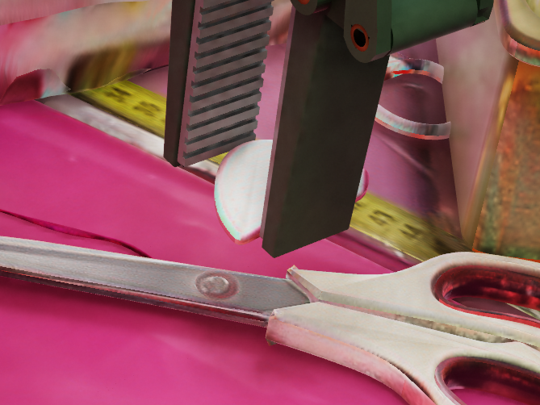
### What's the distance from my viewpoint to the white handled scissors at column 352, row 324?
25.7 inches.

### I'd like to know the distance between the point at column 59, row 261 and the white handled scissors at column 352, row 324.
3.1 inches.

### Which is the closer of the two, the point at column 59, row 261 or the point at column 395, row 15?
The point at column 395, row 15.

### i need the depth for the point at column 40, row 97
28.8 inches.

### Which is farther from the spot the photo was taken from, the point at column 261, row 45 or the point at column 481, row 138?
The point at column 481, row 138.

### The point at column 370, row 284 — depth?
26.3 inches.

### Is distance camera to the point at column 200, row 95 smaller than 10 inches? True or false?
False.

